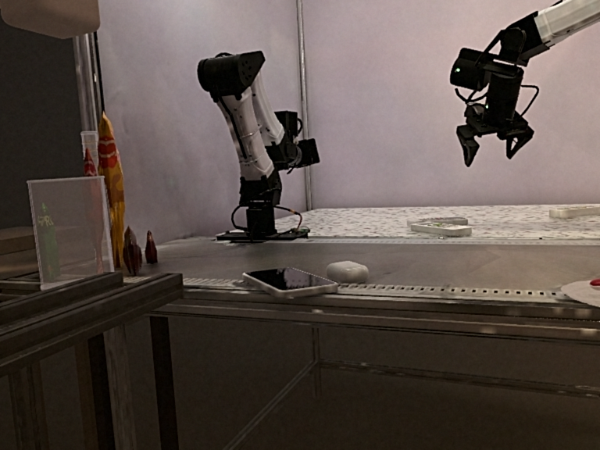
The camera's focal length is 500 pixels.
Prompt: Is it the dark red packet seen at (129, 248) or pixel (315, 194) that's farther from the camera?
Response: Pixel (315, 194).

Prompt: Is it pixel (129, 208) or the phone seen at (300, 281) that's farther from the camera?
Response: Pixel (129, 208).

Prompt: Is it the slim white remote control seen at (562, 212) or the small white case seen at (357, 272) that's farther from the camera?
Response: The slim white remote control.

